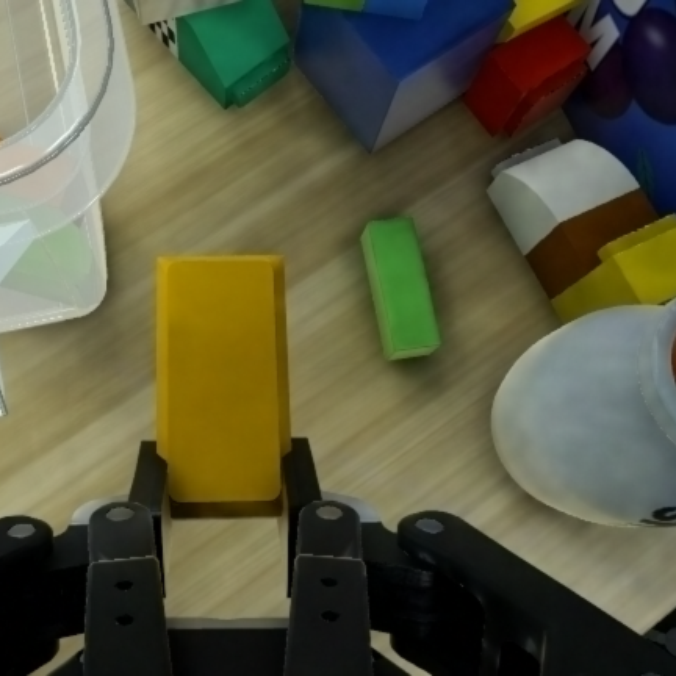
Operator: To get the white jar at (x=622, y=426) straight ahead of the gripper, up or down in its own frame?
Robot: Up.
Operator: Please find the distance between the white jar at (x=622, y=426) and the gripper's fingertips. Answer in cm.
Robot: 10.2 cm.
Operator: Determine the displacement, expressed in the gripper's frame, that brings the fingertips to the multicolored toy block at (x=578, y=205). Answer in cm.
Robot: Right 11.9 cm / up 5.7 cm / forward 8.6 cm.
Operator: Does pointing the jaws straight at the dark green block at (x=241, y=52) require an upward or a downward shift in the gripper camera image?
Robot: Up.
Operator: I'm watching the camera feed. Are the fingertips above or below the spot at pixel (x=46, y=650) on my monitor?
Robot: Above.
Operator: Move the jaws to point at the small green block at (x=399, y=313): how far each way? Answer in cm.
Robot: Right 6.1 cm / up 2.0 cm.
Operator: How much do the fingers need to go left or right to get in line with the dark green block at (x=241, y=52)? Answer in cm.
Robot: Right 0.7 cm.
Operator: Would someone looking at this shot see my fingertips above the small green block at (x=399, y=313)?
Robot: No.
